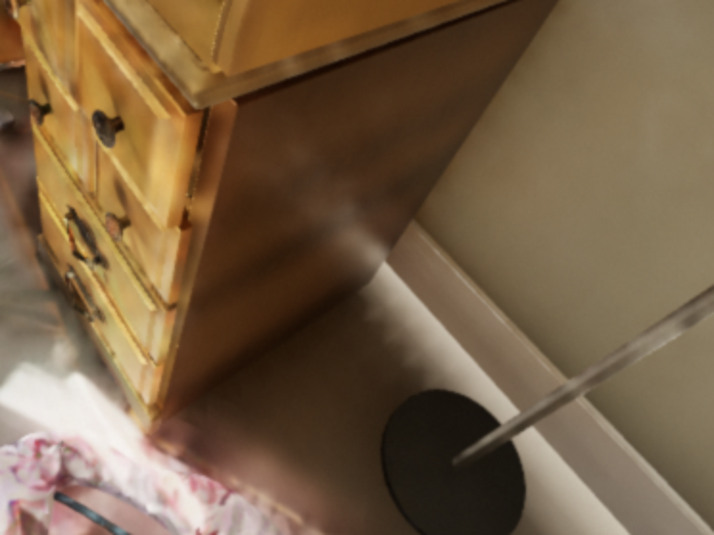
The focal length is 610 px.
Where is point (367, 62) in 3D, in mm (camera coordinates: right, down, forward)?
(8, -176, 506)

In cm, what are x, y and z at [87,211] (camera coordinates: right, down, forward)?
(-33.1, -6.9, 71.8)

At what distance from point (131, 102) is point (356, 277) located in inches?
27.81

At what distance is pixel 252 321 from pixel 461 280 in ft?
1.442

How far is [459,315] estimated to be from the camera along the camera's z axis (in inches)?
47.62

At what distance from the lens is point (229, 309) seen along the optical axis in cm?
77.0

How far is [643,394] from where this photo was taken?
3.355ft

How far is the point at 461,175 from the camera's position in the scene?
1.062 meters

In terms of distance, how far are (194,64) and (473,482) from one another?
0.886m

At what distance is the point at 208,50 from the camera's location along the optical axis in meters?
0.406

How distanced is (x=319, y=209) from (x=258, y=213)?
0.128 metres

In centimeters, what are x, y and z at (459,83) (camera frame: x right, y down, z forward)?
(11.7, -21.7, 70.6)

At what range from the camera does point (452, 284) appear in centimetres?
118.4

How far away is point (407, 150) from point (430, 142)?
0.184ft

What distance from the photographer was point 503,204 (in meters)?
1.029

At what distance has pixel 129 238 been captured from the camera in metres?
0.642

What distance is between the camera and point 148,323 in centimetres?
71.0

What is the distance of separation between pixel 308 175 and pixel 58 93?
0.290 m
